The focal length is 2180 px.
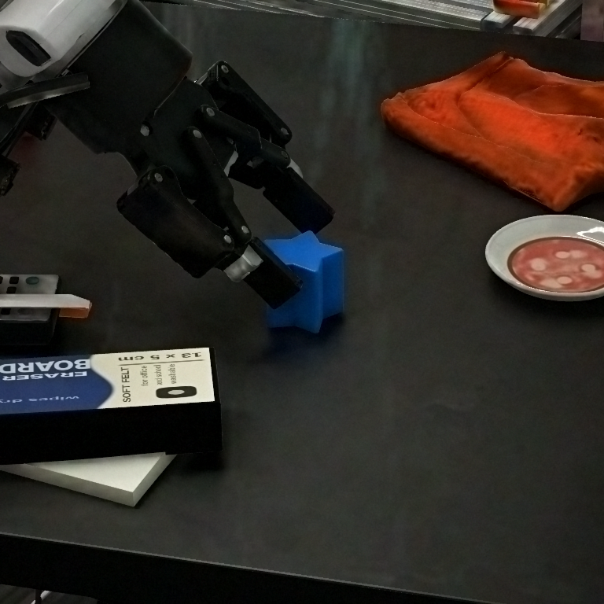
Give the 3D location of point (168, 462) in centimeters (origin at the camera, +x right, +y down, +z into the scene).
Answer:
(-6.5, 7.9, 107.0)

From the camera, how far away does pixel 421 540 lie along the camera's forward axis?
1.020 meters

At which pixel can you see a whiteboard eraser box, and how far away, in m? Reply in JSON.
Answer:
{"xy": [130, 393], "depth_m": 1.060}

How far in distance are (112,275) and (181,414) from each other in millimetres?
193

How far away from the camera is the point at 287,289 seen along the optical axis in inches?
45.00

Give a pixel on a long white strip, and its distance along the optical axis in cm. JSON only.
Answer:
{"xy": [57, 300], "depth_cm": 115.3}

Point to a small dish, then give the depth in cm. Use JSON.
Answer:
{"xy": [543, 256], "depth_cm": 122.7}

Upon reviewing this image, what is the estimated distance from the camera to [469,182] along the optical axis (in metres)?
1.314

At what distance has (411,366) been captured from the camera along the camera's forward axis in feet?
3.757

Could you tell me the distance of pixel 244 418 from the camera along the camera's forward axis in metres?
1.107

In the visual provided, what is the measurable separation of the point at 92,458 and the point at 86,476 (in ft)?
0.047

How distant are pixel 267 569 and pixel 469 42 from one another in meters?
0.579

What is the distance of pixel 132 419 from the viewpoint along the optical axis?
3.452 feet

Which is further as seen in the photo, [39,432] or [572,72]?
[572,72]

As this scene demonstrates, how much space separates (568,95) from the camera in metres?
1.371

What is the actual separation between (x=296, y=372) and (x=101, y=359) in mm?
113

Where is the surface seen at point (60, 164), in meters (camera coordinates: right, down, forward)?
(-0.148, -0.084, 1.339)

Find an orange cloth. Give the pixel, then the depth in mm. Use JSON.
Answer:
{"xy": [533, 108], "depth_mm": 1356}

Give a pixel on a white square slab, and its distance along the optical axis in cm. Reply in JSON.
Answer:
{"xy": [130, 476], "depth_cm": 104.8}

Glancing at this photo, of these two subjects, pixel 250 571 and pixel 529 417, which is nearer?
pixel 250 571

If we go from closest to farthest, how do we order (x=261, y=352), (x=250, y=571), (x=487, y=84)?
(x=250, y=571), (x=261, y=352), (x=487, y=84)

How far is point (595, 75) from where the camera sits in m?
1.435
